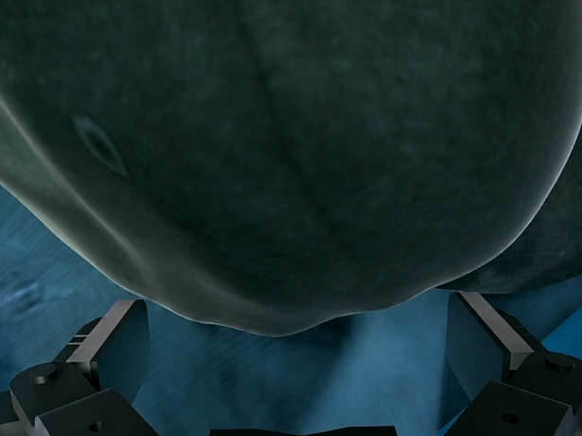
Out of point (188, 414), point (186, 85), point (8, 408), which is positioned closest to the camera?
point (186, 85)

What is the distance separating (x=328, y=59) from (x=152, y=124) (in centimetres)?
2.9

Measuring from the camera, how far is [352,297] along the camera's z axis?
0.124 m

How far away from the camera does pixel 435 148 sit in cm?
9.0

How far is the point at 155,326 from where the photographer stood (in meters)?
0.188

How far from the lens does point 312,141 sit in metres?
0.083

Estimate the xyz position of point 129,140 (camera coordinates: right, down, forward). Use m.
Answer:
(-0.025, -0.012, 0.080)

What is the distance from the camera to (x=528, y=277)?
185 mm

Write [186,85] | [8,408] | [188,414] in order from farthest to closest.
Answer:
[188,414] → [8,408] → [186,85]

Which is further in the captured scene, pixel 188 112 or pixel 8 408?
pixel 8 408

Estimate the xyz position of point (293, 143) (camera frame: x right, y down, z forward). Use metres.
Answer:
(0.000, -0.012, 0.084)

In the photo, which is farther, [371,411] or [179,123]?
[371,411]

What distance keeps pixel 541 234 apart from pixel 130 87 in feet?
0.490

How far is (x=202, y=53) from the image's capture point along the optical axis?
7.4 cm

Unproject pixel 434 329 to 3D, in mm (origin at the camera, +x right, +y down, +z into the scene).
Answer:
(54, 42, 191)

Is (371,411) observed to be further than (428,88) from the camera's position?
Yes

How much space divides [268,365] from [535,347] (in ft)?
0.319

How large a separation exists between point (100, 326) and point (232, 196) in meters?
0.060

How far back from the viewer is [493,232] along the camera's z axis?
0.121m

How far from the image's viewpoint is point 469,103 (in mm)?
88

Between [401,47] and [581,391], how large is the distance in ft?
0.223

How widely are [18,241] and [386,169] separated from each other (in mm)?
161

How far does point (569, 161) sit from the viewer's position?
168 mm
